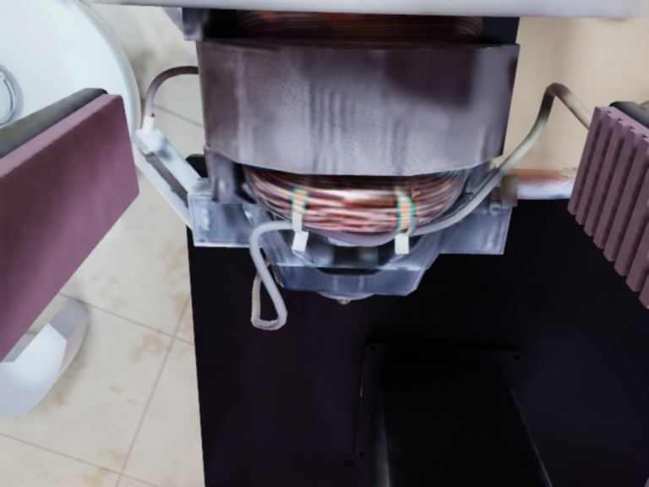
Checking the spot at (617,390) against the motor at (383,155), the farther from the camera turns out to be the spot at (617,390).
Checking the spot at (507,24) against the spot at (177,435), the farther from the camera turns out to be the spot at (177,435).
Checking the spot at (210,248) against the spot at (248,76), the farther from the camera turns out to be the spot at (210,248).
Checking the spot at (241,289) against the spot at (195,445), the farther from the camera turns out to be the spot at (195,445).
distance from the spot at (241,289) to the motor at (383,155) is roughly 46.7 cm
